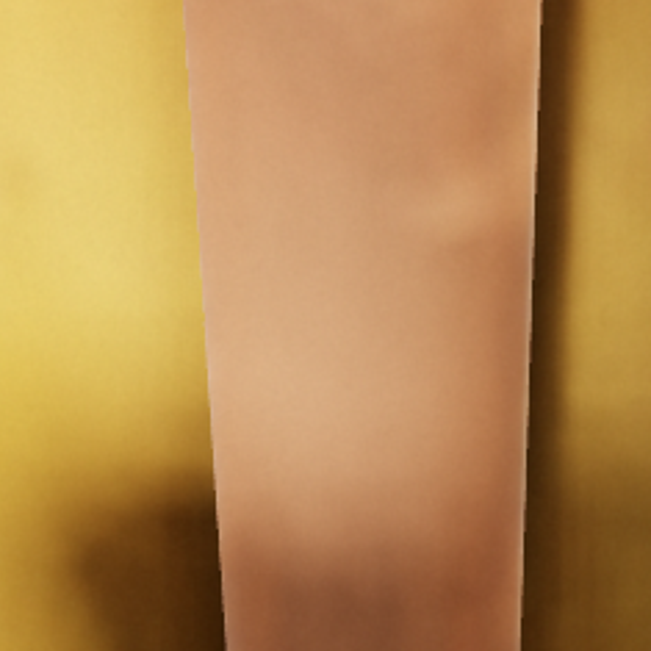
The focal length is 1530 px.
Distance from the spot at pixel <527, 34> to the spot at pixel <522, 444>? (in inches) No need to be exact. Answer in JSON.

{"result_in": 1}

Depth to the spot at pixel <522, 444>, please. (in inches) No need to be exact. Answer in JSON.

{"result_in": 3}

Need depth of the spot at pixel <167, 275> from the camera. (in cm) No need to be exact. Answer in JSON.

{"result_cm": 10}

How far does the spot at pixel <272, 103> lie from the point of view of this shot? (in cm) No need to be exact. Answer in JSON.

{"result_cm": 7}

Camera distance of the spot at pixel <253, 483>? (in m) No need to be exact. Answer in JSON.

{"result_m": 0.09}

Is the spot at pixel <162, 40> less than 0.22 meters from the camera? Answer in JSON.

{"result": true}

